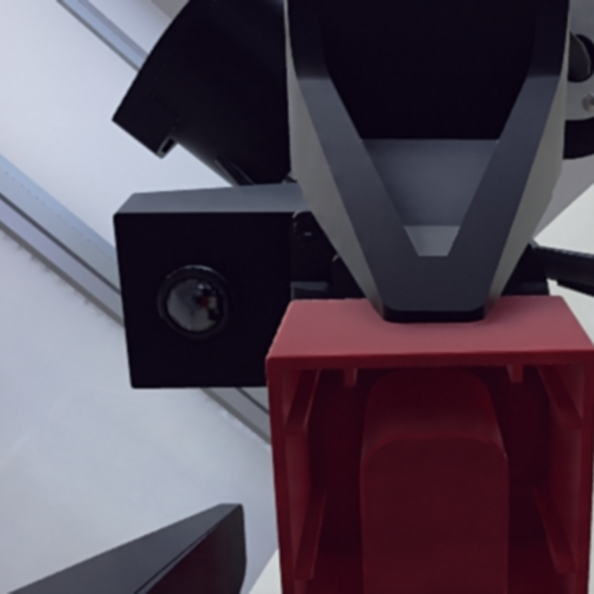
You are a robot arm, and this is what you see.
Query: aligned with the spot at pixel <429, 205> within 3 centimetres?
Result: No.
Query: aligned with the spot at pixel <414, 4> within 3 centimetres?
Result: No.
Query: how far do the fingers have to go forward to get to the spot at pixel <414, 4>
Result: The spot at pixel <414, 4>: 5.5 centimetres.
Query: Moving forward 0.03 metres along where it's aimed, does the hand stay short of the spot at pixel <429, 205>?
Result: No.
